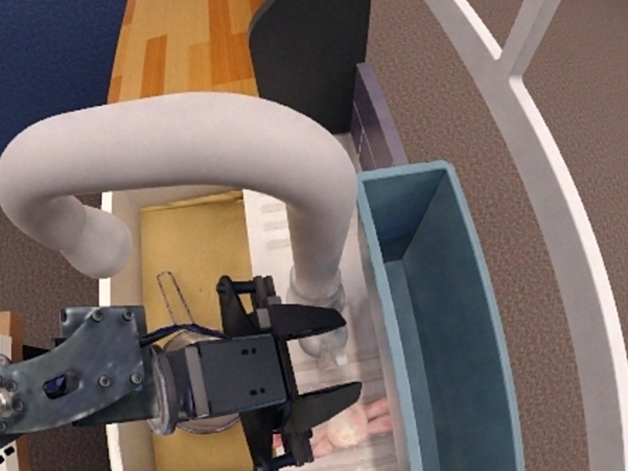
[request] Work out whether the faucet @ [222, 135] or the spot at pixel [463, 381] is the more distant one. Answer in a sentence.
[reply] The spot at pixel [463, 381] lies farther out.
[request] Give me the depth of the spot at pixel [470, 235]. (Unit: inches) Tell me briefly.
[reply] Roughly 6.3 inches.
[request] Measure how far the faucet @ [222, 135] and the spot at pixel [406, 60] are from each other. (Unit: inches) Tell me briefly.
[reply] About 47.4 inches, straight-line.
